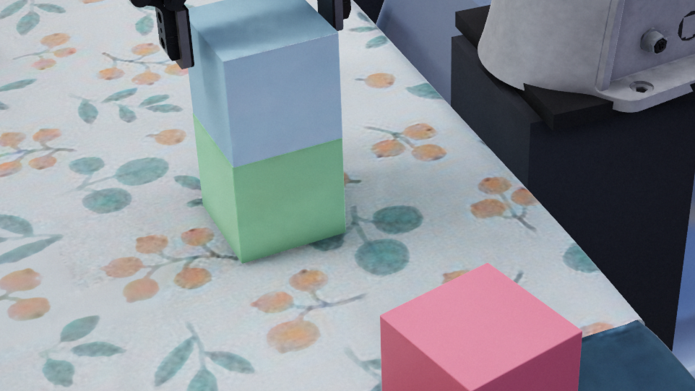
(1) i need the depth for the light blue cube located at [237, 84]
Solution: ~757 mm
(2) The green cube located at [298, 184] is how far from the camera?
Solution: ~813 mm
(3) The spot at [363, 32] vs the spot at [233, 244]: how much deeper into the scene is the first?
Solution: ~237 mm
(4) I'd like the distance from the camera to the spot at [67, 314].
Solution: ~792 mm
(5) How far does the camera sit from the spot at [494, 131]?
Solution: ~1019 mm
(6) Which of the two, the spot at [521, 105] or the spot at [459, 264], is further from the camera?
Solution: the spot at [521, 105]
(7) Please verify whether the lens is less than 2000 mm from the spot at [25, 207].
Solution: yes
